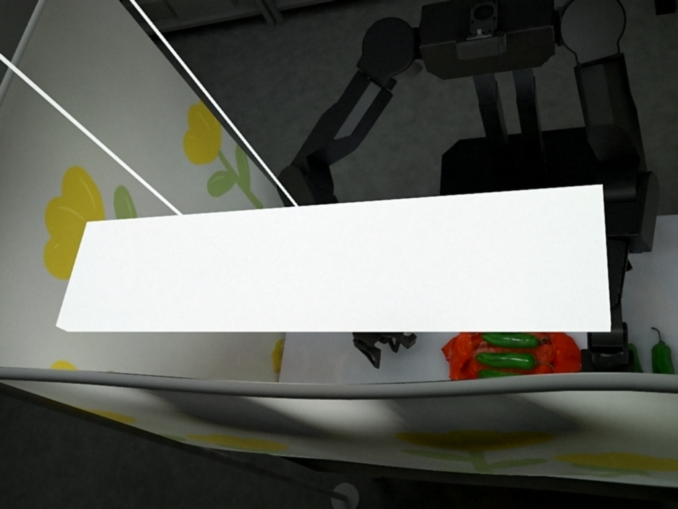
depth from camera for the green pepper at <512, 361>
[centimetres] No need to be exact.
About 147 cm from the camera.

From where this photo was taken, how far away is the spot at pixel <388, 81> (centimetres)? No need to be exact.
139 cm or so.

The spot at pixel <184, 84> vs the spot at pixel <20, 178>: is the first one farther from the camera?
yes

